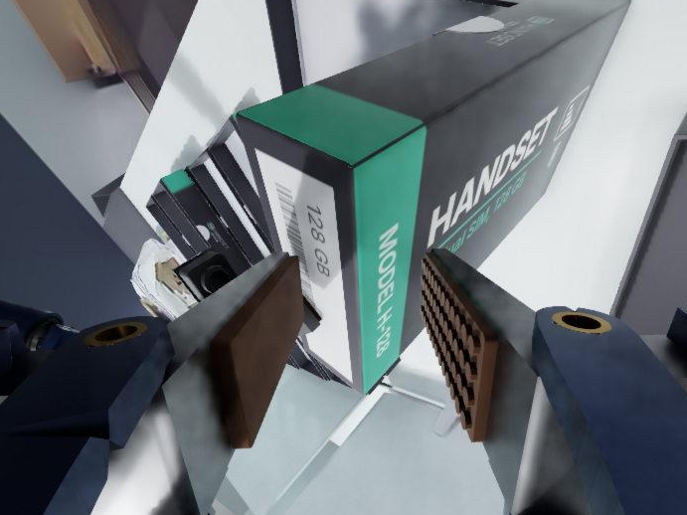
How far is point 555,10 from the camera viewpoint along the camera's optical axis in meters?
0.153

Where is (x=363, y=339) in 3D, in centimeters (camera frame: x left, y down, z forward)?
(-0.8, 2.9, 10.9)

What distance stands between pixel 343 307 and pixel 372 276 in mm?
16

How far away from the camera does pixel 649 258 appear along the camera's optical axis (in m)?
0.205

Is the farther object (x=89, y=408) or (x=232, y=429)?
(x=232, y=429)

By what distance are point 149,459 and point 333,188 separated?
56mm

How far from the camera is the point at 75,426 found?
1.02 inches

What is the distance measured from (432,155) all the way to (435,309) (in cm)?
4.0

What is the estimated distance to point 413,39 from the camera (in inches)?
9.59

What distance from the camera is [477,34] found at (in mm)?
130

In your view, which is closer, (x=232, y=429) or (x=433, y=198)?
(x=232, y=429)

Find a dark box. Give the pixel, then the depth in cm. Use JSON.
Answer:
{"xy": [500, 97], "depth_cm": 10.3}

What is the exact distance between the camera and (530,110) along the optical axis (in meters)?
0.129

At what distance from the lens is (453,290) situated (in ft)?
0.210

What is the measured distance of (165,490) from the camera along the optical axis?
4.0 centimetres

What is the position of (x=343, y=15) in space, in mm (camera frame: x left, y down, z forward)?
(-4, -169, 274)

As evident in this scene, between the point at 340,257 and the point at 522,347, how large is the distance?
2.14 inches

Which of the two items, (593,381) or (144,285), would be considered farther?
(144,285)
